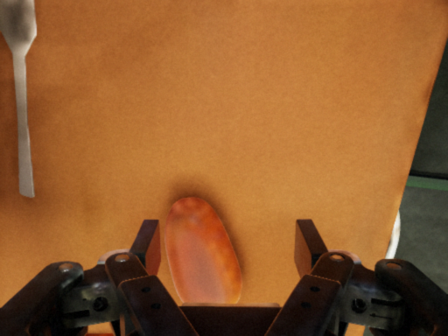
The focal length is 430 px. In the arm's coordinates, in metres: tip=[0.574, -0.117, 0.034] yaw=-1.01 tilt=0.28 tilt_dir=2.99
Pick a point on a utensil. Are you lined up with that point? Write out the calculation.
Utensil: pixel (11, 11)
Spot straight below the gripper: (247, 169)
Gap right in the picture: about -0.140 m
Gap up in the picture: about 0.090 m
Picture right, in the arm's axes = (cos(yaw), sin(yaw)) = (cos(-1.01), sin(-1.01)) = (0.532, -0.847)
Picture up, in the arm's axes = (-sin(yaw), cos(yaw)) = (0.847, 0.532)
Move = gap right * picture right + gap up * picture up = -0.140 * (0.532, -0.847) + 0.090 * (0.847, 0.532) = (0.002, 0.166) m
Goal = tip + move = (0.574, -0.117) + (0.002, 0.166) = (0.576, 0.049) m
Length of the move = sqrt(0.002^2 + 0.166^2) = 0.166 m
Lined up (within 0.02 m)? 0.166 >= 0.02, so no
